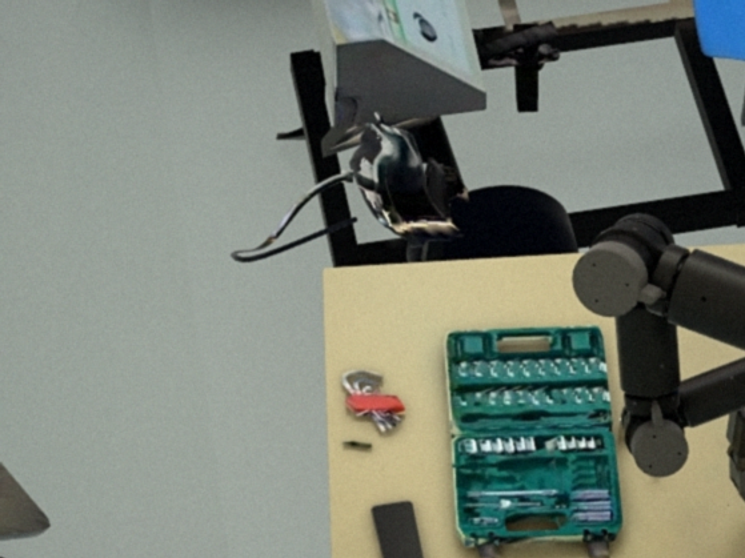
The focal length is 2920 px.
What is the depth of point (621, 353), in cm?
389.9
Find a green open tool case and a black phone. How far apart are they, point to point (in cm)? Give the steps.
Green open tool case: pixel (483, 406), depth ≈ 449.3 cm
Black phone: pixel (401, 556), depth ≈ 434.8 cm
Offset in the image plane ≈ 25.5 cm
Depth offset = 449.3 - 434.8 = 14.5 cm
Straight-line distance = √(offset in the image plane² + depth offset²) = √(25.5² + 14.5²) = 29.3 cm
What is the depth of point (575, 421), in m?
4.477
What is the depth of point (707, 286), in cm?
373.4
